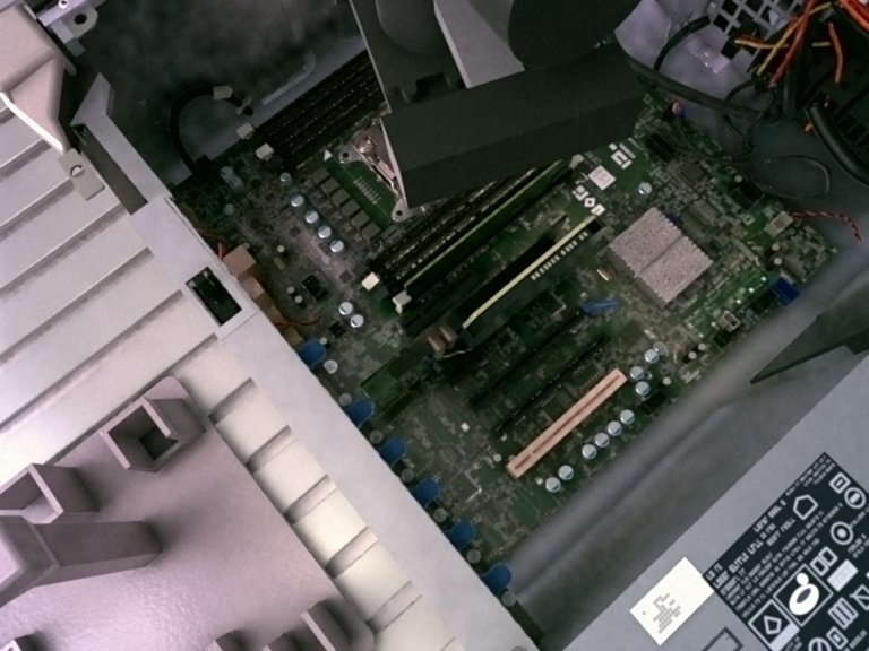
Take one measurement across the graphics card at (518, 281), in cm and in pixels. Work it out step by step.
True size ≈ 15.4 cm
Edge pixels: (372, 403), (598, 215)
Size in pixels = √((598 - 372)² + (403 - 215)²) = 294 px
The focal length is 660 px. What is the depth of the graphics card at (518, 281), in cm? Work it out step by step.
Depth = focal length · true size / size in pixels = 660 · 15.4 / 294 = 34.6 cm
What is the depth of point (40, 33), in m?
0.284
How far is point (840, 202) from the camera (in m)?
0.428
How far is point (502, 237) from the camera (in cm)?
41.7
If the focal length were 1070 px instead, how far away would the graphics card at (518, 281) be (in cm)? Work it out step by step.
Depth = focal length · true size / size in pixels = 1070 · 15.4 / 294 = 56.0 cm
